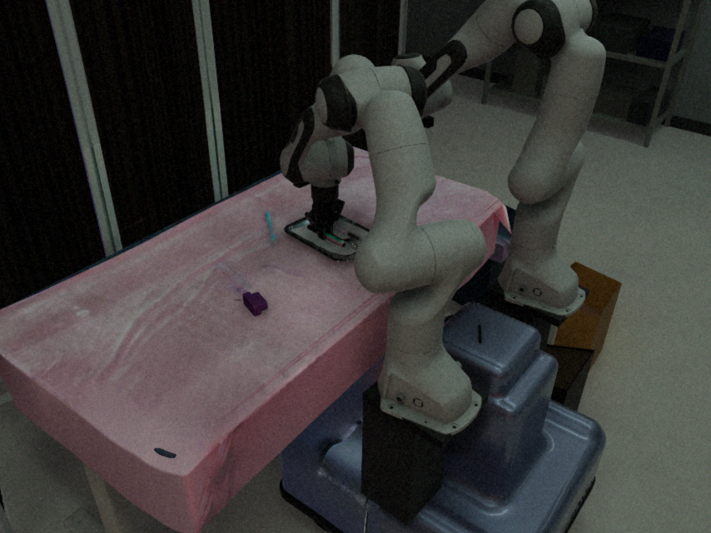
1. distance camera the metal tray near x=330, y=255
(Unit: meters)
1.84 metres
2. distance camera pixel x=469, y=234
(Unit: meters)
1.20 metres
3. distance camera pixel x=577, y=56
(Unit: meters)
1.33 metres
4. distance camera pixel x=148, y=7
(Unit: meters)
2.00 metres
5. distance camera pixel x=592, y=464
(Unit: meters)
1.73 metres
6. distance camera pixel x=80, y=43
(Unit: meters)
1.83 metres
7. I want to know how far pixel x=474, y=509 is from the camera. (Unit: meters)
1.58 metres
